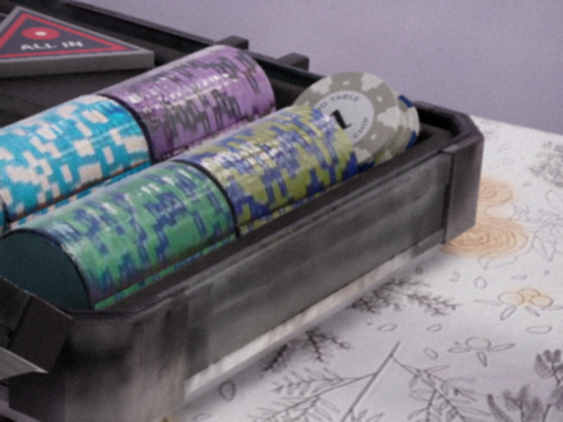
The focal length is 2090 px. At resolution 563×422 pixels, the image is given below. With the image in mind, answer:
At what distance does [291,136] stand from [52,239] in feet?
0.367

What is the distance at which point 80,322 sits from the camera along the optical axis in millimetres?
554

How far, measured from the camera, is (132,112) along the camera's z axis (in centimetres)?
67.4

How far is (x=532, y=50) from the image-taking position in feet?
2.990

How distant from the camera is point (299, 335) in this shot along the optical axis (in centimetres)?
65.6

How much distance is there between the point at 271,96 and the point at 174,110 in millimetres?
51

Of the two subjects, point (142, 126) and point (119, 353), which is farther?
point (142, 126)

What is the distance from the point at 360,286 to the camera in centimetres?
65.7

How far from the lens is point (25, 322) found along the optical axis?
1.683 ft

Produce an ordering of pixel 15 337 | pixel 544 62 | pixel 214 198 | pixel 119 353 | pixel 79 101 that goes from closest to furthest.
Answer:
pixel 15 337 → pixel 119 353 → pixel 214 198 → pixel 79 101 → pixel 544 62

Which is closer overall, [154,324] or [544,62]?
[154,324]

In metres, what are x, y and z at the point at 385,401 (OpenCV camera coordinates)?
(0.031, 0.057, 0.620)

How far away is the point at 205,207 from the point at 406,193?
0.081 metres

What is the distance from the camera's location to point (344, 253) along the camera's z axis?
2.116ft

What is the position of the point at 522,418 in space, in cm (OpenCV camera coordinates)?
(7.1, 6.1, 61.6)

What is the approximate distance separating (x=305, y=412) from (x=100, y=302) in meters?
0.075

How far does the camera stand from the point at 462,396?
626mm

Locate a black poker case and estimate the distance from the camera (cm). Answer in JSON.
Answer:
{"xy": [111, 359], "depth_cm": 56.0}
